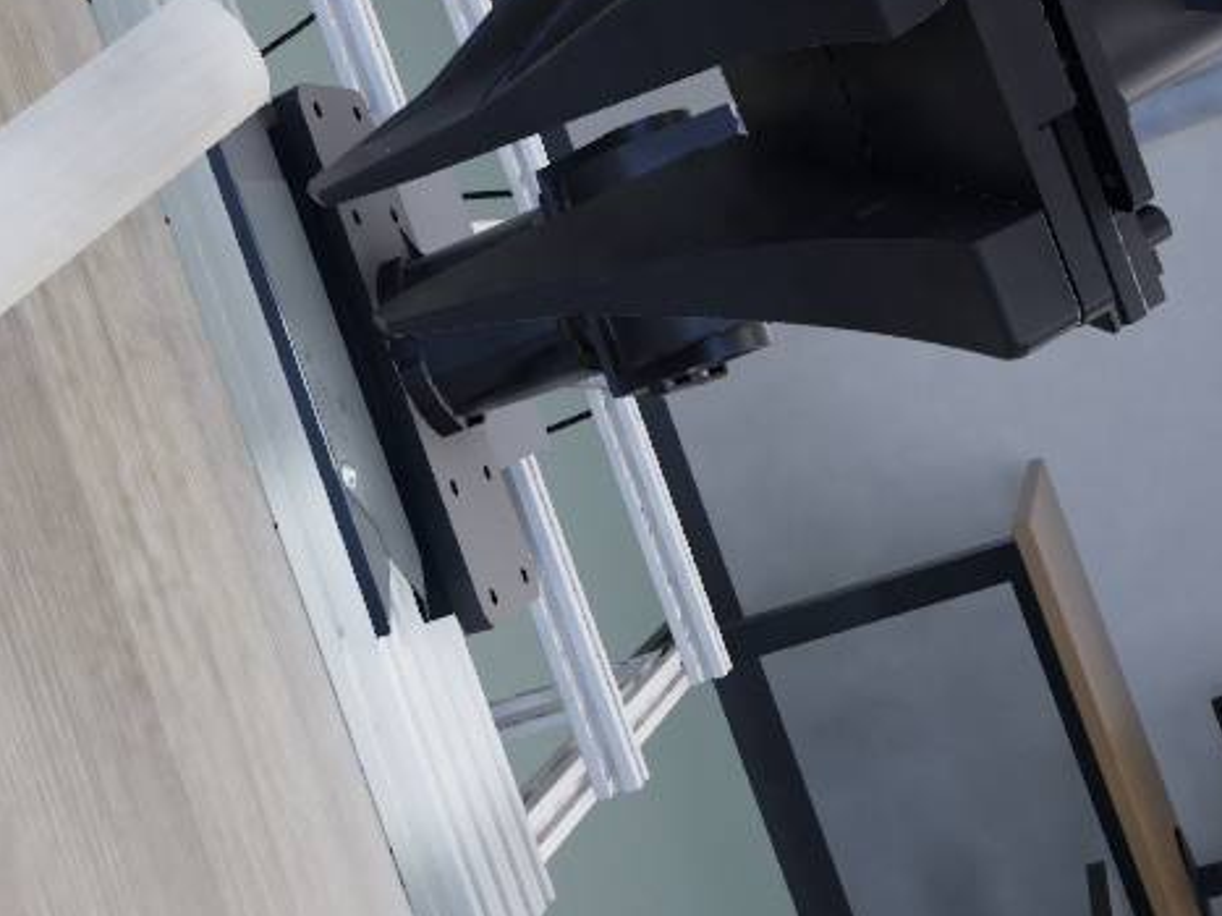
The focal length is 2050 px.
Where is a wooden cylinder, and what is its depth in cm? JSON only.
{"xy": [11, 184], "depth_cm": 40.8}
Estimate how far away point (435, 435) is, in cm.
71.0
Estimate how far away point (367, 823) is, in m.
0.62
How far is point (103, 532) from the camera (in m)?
0.53
